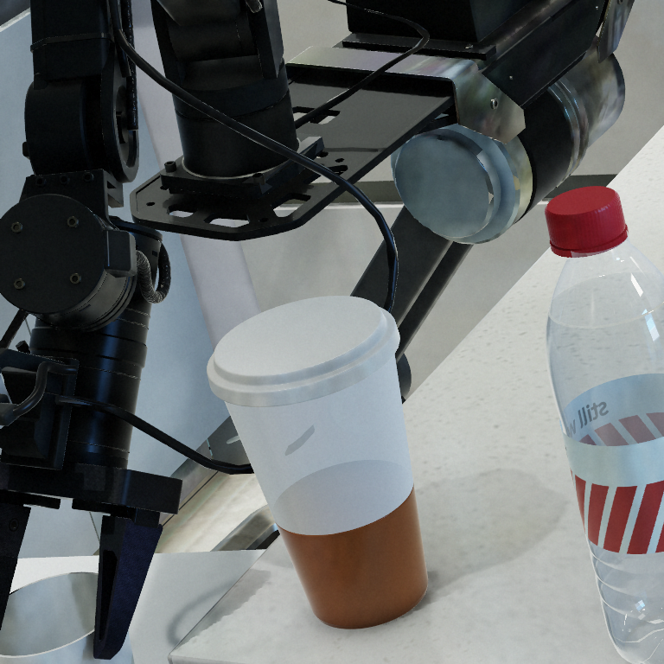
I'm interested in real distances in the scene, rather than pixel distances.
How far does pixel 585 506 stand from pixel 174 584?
459 millimetres

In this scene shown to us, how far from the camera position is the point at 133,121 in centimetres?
110.8

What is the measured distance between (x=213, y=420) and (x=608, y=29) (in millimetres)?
1317

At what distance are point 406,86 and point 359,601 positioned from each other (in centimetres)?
72.7

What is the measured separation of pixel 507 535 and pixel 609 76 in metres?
0.901

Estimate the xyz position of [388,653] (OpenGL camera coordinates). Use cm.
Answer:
(2.7, -15.2, -101.9)

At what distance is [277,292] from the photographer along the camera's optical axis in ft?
9.618

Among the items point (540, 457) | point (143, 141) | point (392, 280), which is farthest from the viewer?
point (143, 141)

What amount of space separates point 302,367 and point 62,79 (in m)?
0.223

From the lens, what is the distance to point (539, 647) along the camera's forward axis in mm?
992

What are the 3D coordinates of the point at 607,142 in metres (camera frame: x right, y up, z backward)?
(0.328, 0.226, -2.567)

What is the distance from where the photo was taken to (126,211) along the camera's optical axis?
2864mm

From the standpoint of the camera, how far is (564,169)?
1857mm

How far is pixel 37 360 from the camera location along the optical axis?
3.412 feet

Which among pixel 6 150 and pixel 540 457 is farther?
pixel 6 150

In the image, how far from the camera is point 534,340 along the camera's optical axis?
4.245 feet

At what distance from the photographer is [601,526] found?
92.0cm

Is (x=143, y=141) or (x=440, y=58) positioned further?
(x=143, y=141)

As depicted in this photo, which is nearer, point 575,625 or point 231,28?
point 575,625

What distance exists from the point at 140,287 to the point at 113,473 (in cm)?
9.3

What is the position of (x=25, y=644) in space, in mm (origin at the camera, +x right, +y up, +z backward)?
(-158, -161, -1111)

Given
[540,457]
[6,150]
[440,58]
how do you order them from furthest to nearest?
1. [6,150]
2. [440,58]
3. [540,457]

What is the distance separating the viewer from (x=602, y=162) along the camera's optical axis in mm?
2584
